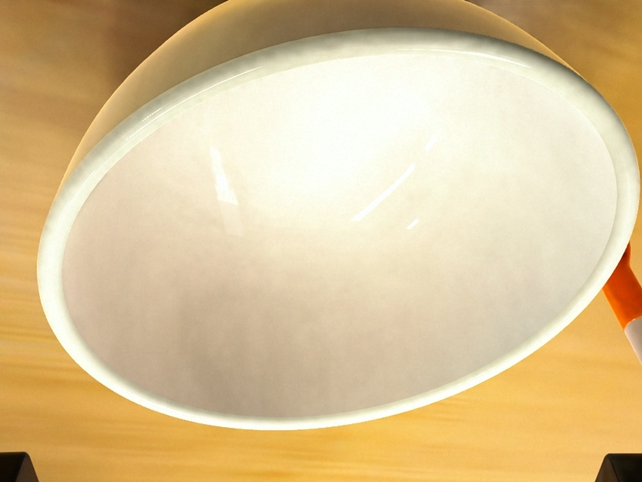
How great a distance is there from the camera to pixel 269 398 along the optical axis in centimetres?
20.7

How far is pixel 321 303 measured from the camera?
0.223 meters

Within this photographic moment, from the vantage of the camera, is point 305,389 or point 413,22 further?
point 305,389

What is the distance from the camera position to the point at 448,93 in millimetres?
191

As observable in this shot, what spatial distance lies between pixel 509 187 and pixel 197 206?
0.085 metres

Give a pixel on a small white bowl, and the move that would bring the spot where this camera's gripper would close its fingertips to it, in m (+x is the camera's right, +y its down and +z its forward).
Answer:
(262, 297), offset (-0.017, -0.013, 0.094)

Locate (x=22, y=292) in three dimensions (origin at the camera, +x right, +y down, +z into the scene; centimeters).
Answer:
(-9.8, 1.7, 24.1)

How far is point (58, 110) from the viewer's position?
0.190m

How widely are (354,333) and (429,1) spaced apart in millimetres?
116

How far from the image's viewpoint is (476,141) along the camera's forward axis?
0.653 ft

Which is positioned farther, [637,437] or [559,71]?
[637,437]

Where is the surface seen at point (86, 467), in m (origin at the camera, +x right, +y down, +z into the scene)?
(-0.109, 0.105, 0.341)

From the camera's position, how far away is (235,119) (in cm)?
19.2

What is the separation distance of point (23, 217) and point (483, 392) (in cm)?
22.4

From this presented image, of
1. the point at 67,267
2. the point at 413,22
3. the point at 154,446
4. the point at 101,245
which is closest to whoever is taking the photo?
the point at 413,22

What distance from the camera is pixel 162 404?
7.33 inches

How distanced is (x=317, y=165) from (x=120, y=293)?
66 millimetres

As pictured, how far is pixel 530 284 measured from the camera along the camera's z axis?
0.196 m
